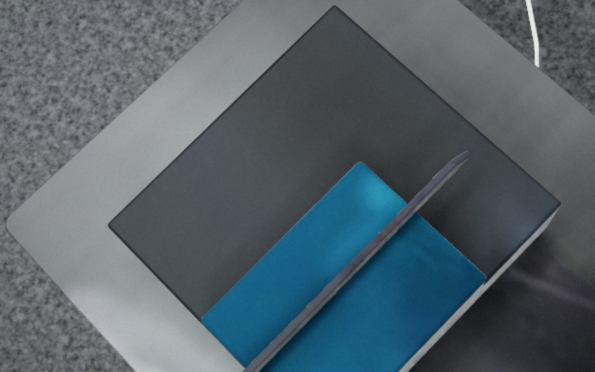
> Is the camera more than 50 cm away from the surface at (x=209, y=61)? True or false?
True.
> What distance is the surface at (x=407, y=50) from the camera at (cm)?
122 cm.
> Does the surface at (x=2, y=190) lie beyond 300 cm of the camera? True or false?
False.
